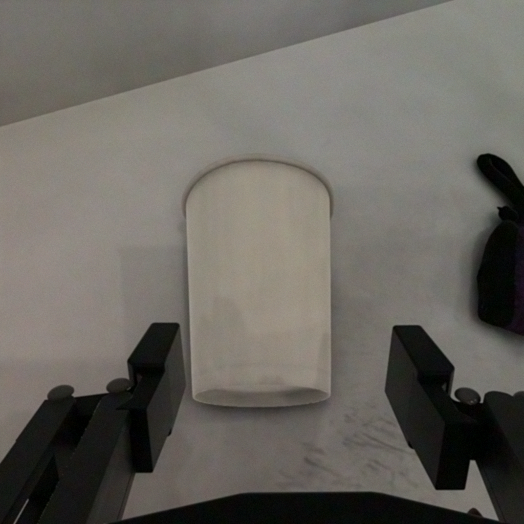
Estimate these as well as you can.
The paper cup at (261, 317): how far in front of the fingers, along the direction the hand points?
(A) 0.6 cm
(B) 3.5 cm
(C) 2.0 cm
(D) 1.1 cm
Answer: B
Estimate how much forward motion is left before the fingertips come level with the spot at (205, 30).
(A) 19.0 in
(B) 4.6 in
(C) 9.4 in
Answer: C
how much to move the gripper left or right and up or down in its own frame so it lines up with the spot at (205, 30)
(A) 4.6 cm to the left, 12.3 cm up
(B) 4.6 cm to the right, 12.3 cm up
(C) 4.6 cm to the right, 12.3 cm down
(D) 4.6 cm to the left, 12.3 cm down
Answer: A
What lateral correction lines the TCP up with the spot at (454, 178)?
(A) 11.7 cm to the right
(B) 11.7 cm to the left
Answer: A
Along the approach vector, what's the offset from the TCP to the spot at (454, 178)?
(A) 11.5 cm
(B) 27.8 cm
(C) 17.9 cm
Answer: C
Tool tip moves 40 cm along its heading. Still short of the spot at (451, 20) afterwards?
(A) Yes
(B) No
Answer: B
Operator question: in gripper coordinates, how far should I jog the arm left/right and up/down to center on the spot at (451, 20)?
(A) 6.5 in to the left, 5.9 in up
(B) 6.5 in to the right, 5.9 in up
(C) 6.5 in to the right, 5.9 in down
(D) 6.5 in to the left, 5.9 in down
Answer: B
